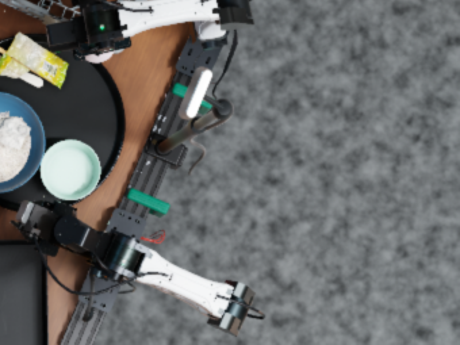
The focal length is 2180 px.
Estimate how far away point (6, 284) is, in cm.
433.0
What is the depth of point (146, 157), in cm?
436.3
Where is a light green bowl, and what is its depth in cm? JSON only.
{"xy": [79, 179], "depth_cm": 435.9}
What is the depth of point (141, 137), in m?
4.386
